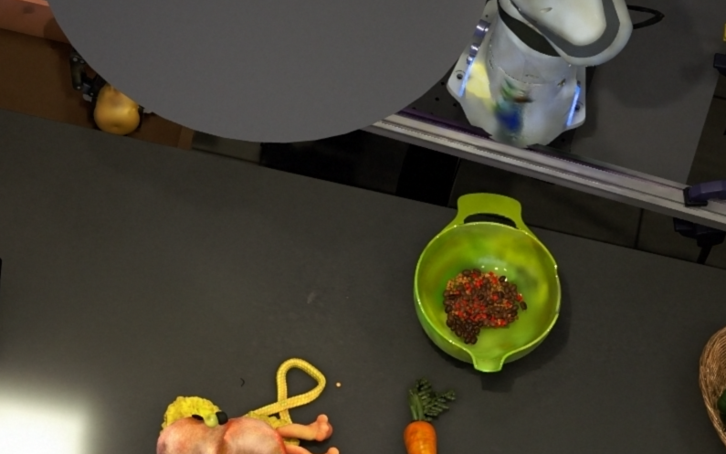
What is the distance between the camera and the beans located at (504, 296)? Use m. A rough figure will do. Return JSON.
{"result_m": 4.6}

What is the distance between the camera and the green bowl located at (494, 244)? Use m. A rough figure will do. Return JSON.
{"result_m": 4.6}

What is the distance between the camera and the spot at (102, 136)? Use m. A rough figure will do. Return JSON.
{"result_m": 4.7}

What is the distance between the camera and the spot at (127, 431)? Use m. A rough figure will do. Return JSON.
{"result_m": 4.5}

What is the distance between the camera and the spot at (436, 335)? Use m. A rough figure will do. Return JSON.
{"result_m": 4.5}

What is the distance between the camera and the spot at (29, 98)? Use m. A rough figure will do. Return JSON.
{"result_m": 4.8}

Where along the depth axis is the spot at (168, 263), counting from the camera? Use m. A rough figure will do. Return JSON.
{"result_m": 4.6}

